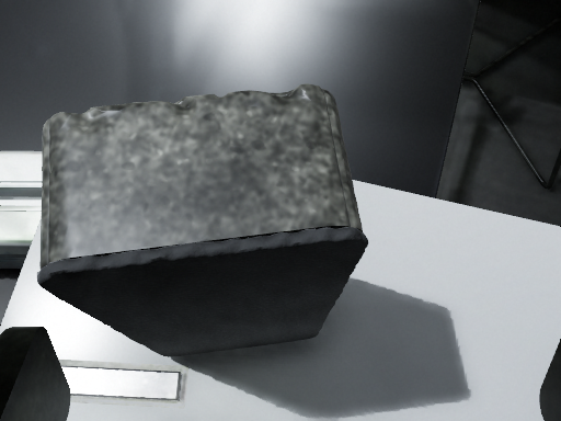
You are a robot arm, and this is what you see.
Roughly how far is the point at (91,162) from the grey block at (117,247) in the actual scene, in centimetres? Digits only.

1.5

what's the real distance the point at (483,160) to the point at (340,226)
Give it in centimetres. Digits only.

127.3

Could you estimate how far the grey block at (117,247) is from the camera, in centimetres? Digits only.

9.1

